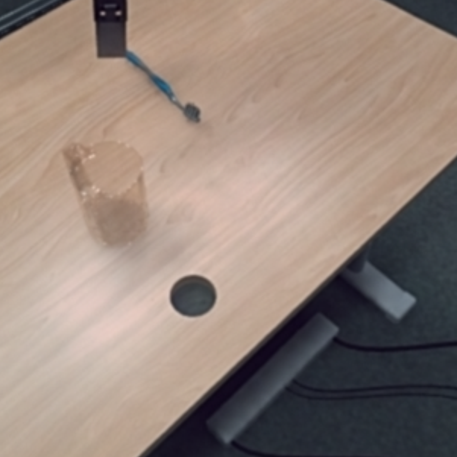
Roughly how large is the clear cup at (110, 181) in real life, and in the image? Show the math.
Physical size ≈ 12.0 cm
Endpoints: (97, 142), (131, 244)
Apparent size = √((131 − 97)² + (244 − 142)²) = 108 px
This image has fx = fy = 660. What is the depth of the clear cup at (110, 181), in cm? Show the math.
Distance = focal length × physical size ÷ apparent size = 660 × 12.0 ÷ 108 = 73.3 cm
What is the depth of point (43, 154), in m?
0.838
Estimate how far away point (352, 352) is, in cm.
131.5
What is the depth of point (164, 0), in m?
1.022
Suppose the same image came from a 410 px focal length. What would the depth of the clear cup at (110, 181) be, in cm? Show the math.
Distance = focal length × physical size ÷ apparent size = 410 × 12.0 ÷ 108 = 45.6 cm
